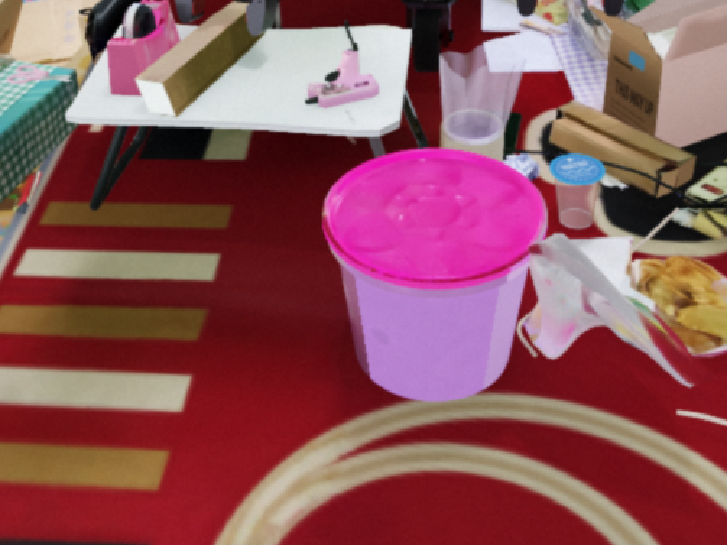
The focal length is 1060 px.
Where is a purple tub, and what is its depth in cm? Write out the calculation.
Location: (476, 350)
Opposite edges: (349, 321), (512, 334)
Apparent size = √((512 − 349)² + (334 − 321)²) = 164 px
True size ≈ 20.4 cm
Distance = focal length × true size / apparent size = 1060 × 20.4 / 164 = 131.9 cm
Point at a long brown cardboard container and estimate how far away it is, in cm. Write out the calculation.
Location: (185, 78)
Opposite edges: (183, 39), (216, 79)
Apparent size = √((216 − 183)² + (79 − 39)²) = 52 px
True size ≈ 8.2 cm
Distance = focal length × true size / apparent size = 1060 × 8.2 / 52 = 167.2 cm
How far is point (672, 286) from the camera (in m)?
1.459
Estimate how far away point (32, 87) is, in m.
1.883
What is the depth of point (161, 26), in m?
1.696
